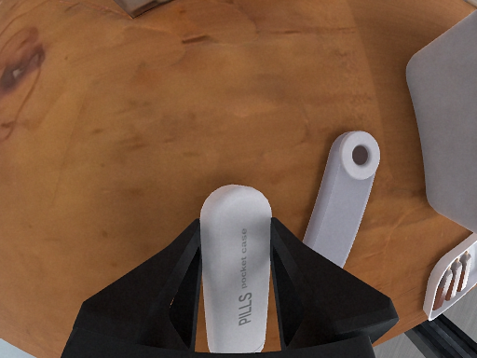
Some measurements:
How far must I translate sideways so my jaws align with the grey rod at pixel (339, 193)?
Something like 6.4 centimetres right.
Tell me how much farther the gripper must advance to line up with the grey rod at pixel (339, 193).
Close to 1.8 centimetres.
